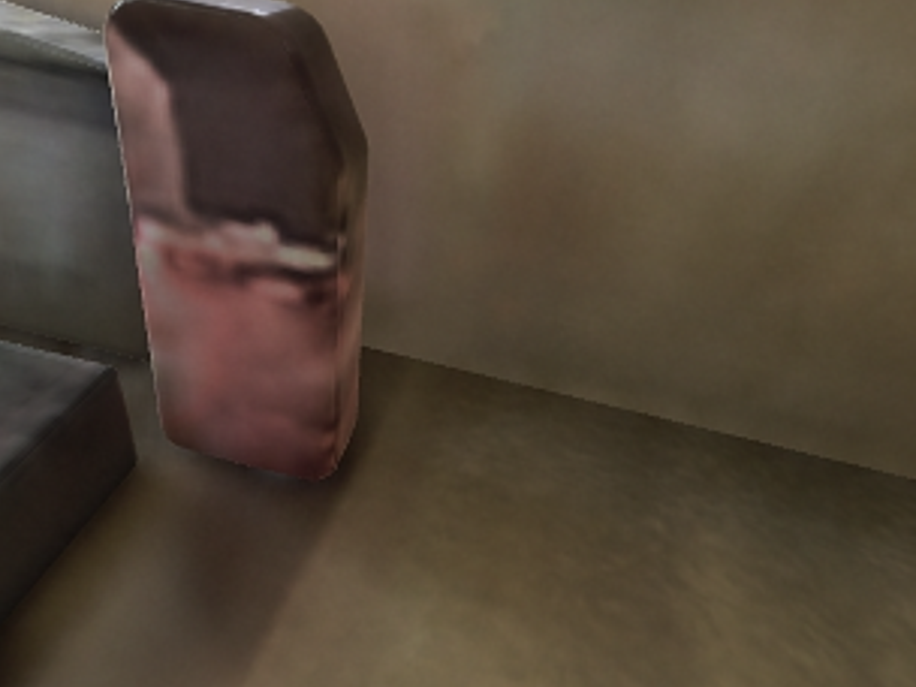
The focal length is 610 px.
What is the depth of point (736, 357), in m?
0.287
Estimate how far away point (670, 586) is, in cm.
23.1
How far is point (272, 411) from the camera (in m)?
0.225
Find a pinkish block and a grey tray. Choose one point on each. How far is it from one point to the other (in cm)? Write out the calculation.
Pinkish block: at (260, 170), depth ≈ 17.3 cm
Grey tray: at (13, 158), depth ≈ 23.9 cm
Difference in the image plane ≈ 11.9 cm
Depth difference = 23.9 − 17.3 = 6.6 cm
Distance = √(difference in the image plane² + depth difference²) = √(11.9² + 6.6²) = 13.6 cm
